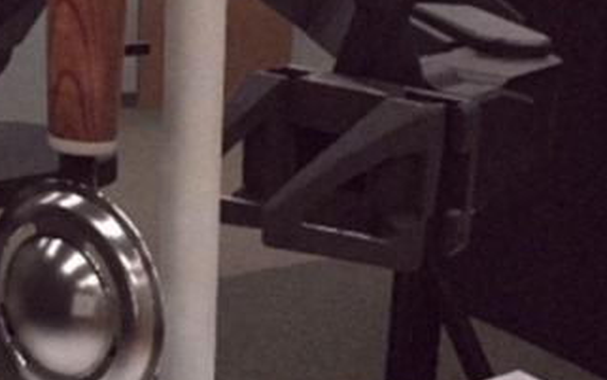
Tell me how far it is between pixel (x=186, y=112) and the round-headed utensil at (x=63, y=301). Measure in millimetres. ~69 mm
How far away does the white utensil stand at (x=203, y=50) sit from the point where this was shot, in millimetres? ~294 mm
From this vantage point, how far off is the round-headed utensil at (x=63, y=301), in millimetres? ~272 mm
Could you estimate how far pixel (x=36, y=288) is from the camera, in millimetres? ~275 mm
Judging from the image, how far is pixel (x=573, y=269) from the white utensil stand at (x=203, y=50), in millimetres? ~1993 mm
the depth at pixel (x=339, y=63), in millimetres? ~408 mm
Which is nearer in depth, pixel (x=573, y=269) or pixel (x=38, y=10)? pixel (x=38, y=10)
